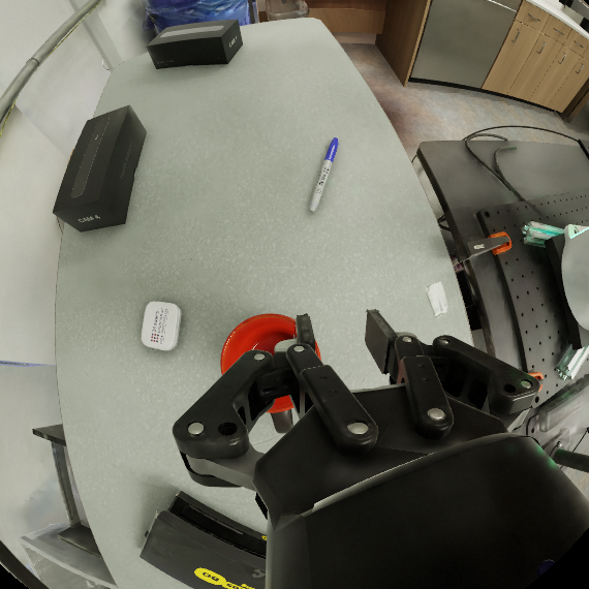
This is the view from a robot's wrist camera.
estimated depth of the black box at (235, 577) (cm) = 21.3
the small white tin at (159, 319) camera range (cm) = 31.9
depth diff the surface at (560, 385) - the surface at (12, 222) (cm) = -15.8
